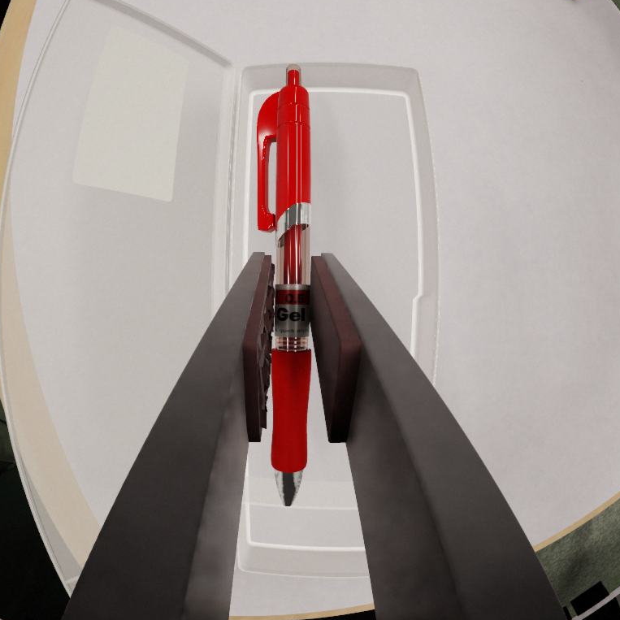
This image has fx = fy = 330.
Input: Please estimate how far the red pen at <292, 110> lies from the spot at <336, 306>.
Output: approximately 6.9 centimetres
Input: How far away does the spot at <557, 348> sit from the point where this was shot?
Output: approximately 12.1 centimetres
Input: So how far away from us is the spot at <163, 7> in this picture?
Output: approximately 11.7 centimetres
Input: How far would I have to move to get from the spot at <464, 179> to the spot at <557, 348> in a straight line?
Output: approximately 8.6 centimetres
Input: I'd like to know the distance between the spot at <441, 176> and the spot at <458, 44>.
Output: approximately 8.2 centimetres
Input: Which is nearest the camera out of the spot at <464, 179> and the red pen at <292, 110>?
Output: the red pen at <292, 110>
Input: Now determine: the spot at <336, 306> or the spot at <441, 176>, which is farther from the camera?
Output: the spot at <441, 176>
